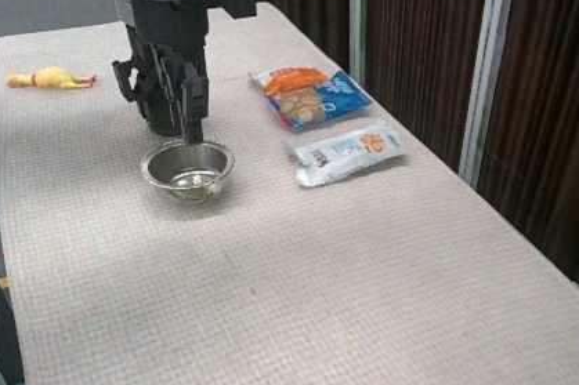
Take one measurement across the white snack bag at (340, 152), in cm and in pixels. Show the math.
True span ≈ 17.0 cm
Opposite edges: (295, 164), (399, 138)
Apparent span = √((399 − 295)² + (164 − 138)²) = 107 px
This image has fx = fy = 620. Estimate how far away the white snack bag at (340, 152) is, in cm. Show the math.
Distance = focal length × true span / apparent span = 620 × 17.0 / 107 = 98.5 cm
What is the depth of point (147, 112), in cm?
98.5
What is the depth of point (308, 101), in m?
1.063
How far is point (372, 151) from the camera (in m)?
0.962
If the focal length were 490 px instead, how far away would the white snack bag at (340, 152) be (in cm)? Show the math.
Distance = focal length × true span / apparent span = 490 × 17.0 / 107 = 77.9 cm
